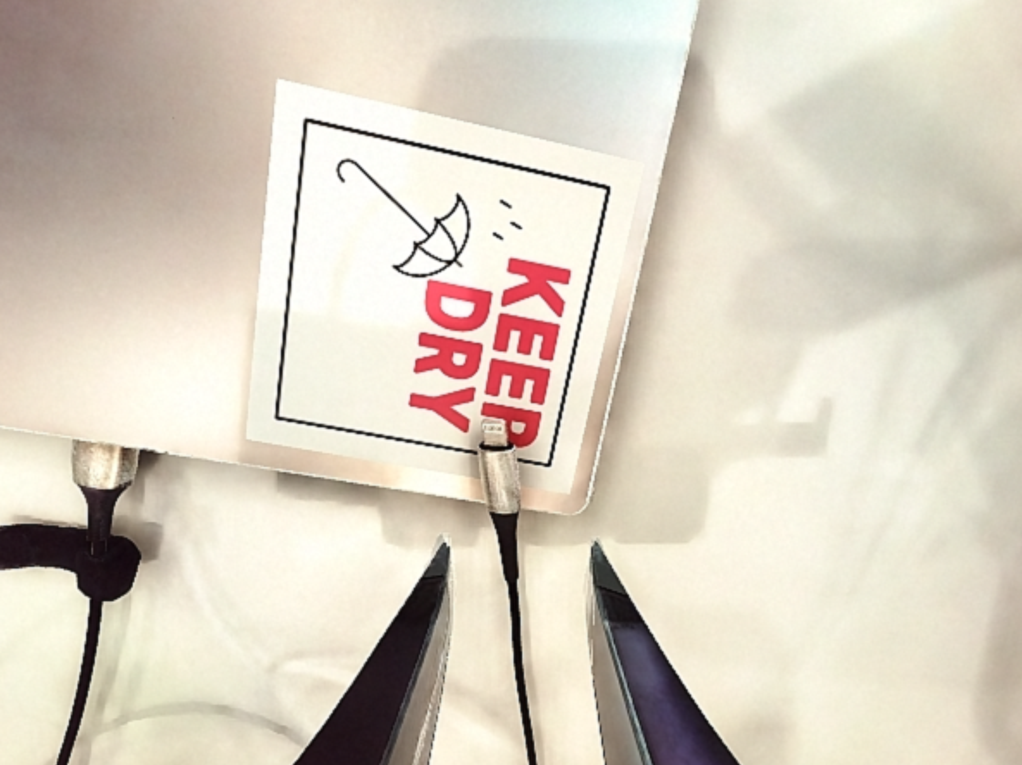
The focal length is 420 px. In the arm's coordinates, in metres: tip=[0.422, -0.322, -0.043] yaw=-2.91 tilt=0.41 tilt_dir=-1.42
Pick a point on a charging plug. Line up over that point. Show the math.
Charging plug: pixel (497, 488)
Where the gripper would land: (516, 502)
Offset right in the image ≈ -0.005 m
Offset up in the image ≈ 0.018 m
Image right, in the arm's axes = (cos(yaw), sin(yaw)) = (cos(-2.91), sin(-2.91)) = (-0.973, -0.230)
Image up, in the arm's axes = (-sin(yaw), cos(yaw)) = (0.230, -0.973)
Move = offset right · image right + offset up · image up = -0.005 · (-0.973, -0.230) + 0.018 · (0.230, -0.973) = (0.009, -0.016) m
New position = tip + move = (0.422, -0.322) + (0.009, -0.016) = (0.431, -0.338) m
Length of the move = √(0.009² + (-0.016)²) = 0.018 m
Lined up before moving (within 0.02 m)? 0.018 < 0.02, so yes
